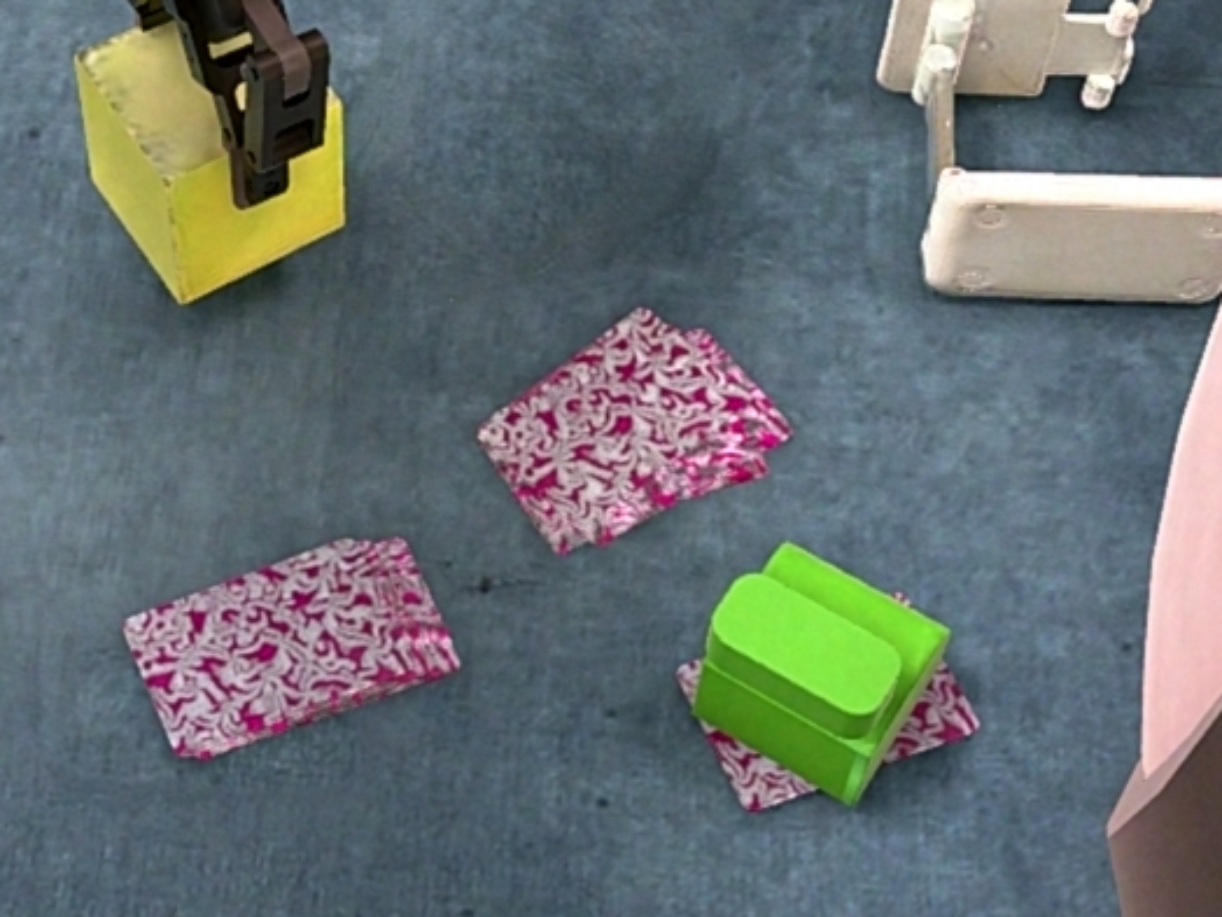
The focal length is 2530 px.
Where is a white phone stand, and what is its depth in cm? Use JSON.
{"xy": [1064, 218], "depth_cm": 91.3}
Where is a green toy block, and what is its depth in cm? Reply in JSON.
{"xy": [789, 640], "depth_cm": 80.3}
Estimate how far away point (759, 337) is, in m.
0.946
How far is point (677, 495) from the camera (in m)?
0.900
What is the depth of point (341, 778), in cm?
83.7
